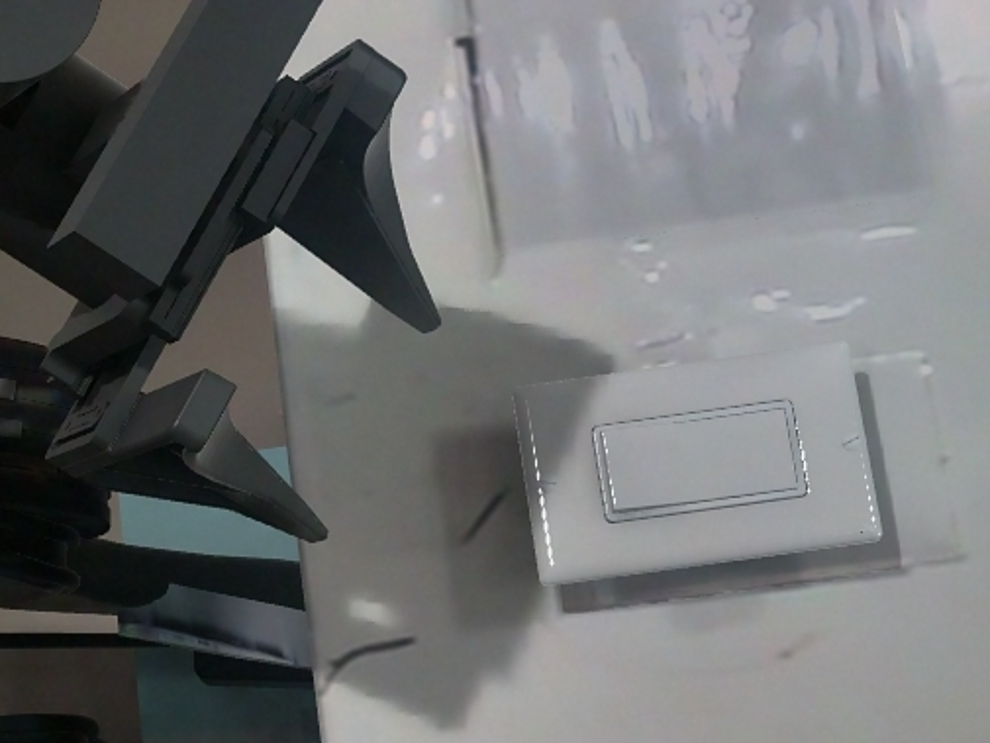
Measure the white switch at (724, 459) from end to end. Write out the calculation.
Actual size ≈ 11.0 cm
Edge pixels: (525, 487), (866, 440)
Size in the image = √((866 - 525)² + (487 - 440)²) = 344 px
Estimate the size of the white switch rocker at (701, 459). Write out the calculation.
Actual size ≈ 6.0 cm
Edge pixels: (605, 472), (791, 448)
Size in the image = √((791 - 605)² + (472 - 448)²) = 188 px
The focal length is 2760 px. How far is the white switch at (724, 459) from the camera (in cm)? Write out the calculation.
Depth = focal length × actual size / size in the image = 2760 × 11.0 / 344 = 88.3 cm
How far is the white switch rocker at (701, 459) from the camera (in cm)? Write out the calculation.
Depth = focal length × actual size / size in the image = 2760 × 6.0 / 188 = 88.1 cm
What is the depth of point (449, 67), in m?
0.964
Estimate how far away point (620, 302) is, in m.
0.938
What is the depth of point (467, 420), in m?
0.933
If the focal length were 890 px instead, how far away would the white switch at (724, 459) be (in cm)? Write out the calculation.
Depth = focal length × actual size / size in the image = 890 × 11.0 / 344 = 28.5 cm
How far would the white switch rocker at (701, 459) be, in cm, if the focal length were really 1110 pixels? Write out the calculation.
Depth = focal length × actual size / size in the image = 1110 × 6.0 / 188 = 35.4 cm
